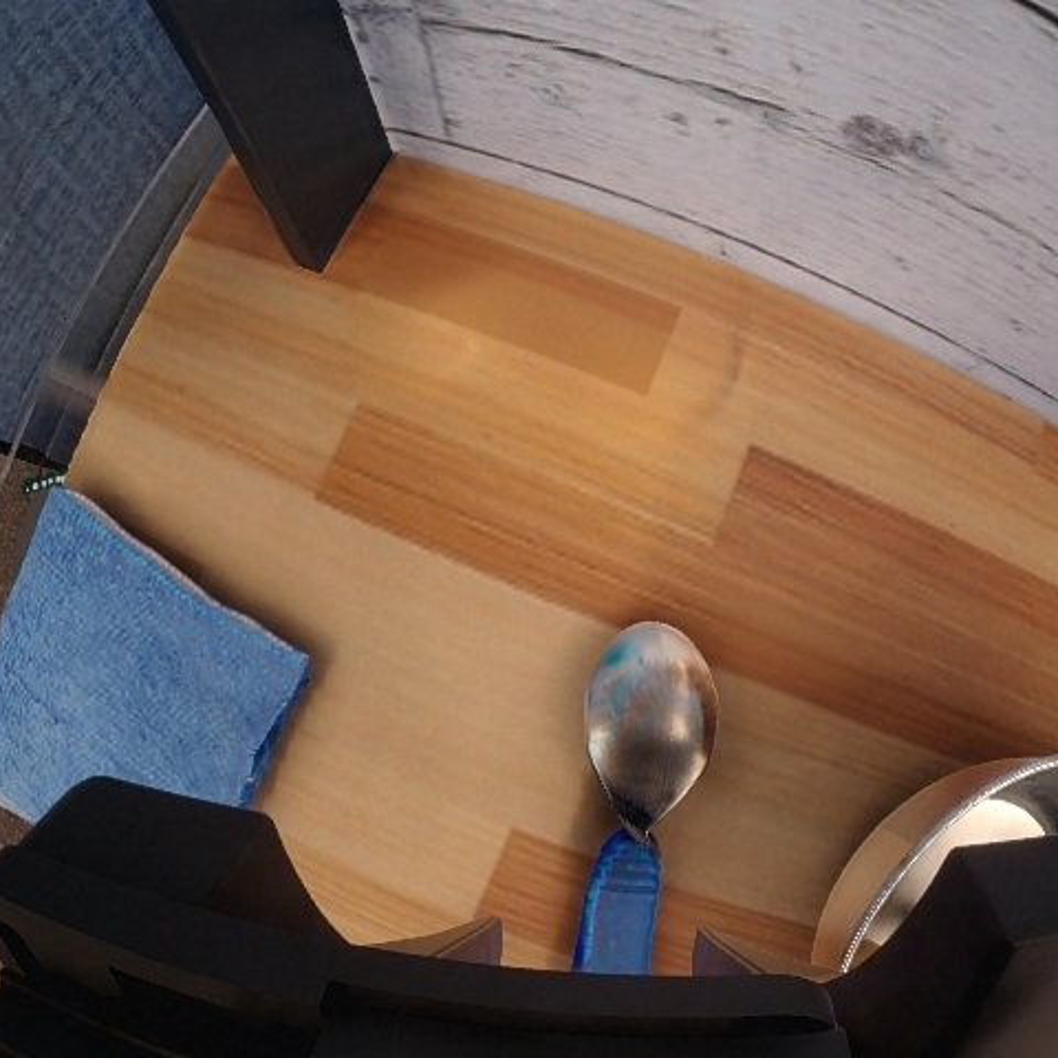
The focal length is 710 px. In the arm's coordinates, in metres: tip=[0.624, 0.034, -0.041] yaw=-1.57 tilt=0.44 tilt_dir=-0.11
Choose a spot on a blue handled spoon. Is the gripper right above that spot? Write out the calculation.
Blue handled spoon: at (671, 691)
Spot straight below the gripper: (595, 900)
Offset right in the image ≈ 0.015 m
Offset up in the image ≈ 0.055 m
Image right, in the arm's axes = (cos(yaw), sin(yaw)) = (cos(-1.57), sin(-1.57)) = (0.001, -1.000)
Image up, in the arm's axes = (-sin(yaw), cos(yaw)) = (1.000, 0.001)
Move = offset right * image right + offset up * image up = 0.015 * (0.001, -1.000) + 0.055 * (1.000, 0.001) = (0.055, -0.015) m
Target = tip + move = (0.624, 0.034) + (0.055, -0.015) = (0.679, 0.019) m
Length of the move = sqrt(0.055^2 + (-0.015)^2) = 0.057 m
Lined up (within 0.02 m)? 0.057 >= 0.02, so no
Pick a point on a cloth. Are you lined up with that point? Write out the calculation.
Cloth: at (87, 677)
Spot straight below the gripper: (595, 900)
Offset right in the image ≈ -0.146 m
Offset up in the image ≈ 0.043 m
Image right, in the arm's axes = (cos(yaw), sin(yaw)) = (cos(-1.57), sin(-1.57)) = (0.001, -1.000)
Image up, in the arm's axes = (-sin(yaw), cos(yaw)) = (1.000, 0.001)
Move = offset right * image right + offset up * image up = -0.146 * (0.001, -1.000) + 0.043 * (1.000, 0.001) = (0.043, 0.146) m
Target = tip + move = (0.624, 0.034) + (0.043, 0.146) = (0.667, 0.180) m
Length of the move = sqrt(0.043^2 + 0.146^2) = 0.152 m
Lined up (within 0.02 m)? 0.152 >= 0.02, so no
